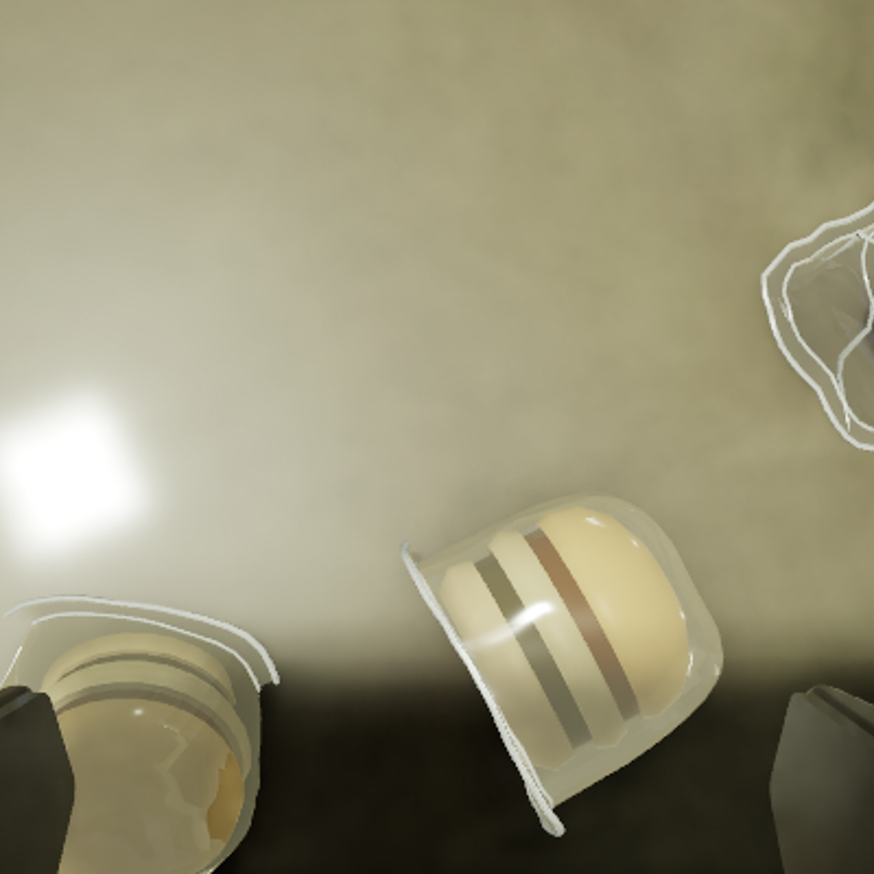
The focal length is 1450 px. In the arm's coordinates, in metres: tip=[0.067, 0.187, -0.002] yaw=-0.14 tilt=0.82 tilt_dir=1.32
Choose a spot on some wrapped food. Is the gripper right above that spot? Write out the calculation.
Wrapped food: at (643, 647)
Spot straight below the gripper: (357, 650)
Offset right in the image ≈ 0.031 m
Offset up in the image ≈ 0.002 m
Image right, in the arm's axes = (cos(yaw), sin(yaw)) = (cos(-0.14), sin(-0.14)) = (0.990, -0.140)
Image up, in the arm's axes = (-sin(yaw), cos(yaw)) = (0.140, 0.990)
Move = offset right · image right + offset up · image up = 0.031 · (0.990, -0.140) + 0.002 · (0.140, 0.990) = (0.031, -0.002) m
Target = tip + move = (0.067, 0.187) + (0.031, -0.002) = (0.098, 0.185) m
Distance to move = √(0.031² + (-0.002)²) = 0.031 m
Lined up (within 0.02 m)? 0.031 ≥ 0.02, so no
